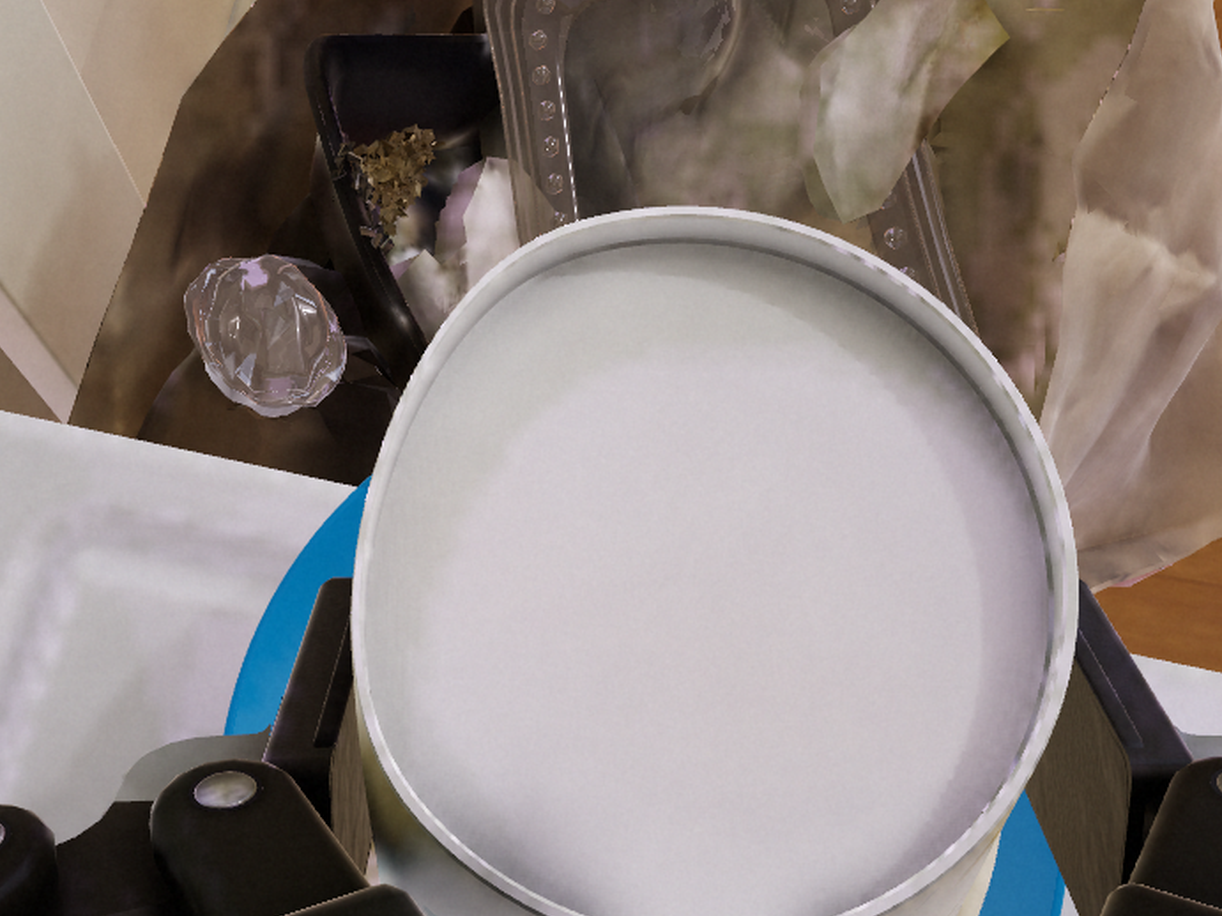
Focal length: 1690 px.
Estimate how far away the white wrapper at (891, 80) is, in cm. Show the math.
Physical size ≈ 4.0 cm
Endpoints: (836, 38), (938, 116)
Size in the image = √((938 - 836)² + (116 - 38)²) = 128 px
Depth = focal length × physical size / size in the image = 1690 × 4.0 / 128 = 52.8 cm
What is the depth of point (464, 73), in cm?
57.0
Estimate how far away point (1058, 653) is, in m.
0.13
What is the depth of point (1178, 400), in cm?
66.5
